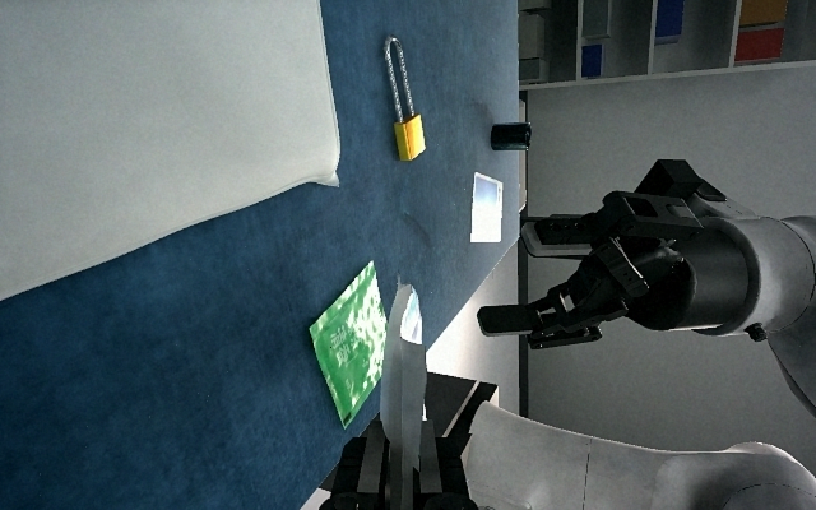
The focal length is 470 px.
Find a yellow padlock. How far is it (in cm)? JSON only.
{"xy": [409, 144], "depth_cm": 40.7}
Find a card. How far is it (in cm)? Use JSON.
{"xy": [491, 195], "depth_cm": 68.6}
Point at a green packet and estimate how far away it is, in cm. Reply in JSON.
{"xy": [339, 334], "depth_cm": 33.9}
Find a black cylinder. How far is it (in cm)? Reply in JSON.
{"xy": [508, 137], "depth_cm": 65.2}
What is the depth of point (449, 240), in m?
0.546
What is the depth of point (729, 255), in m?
0.314
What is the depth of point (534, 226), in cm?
27.8
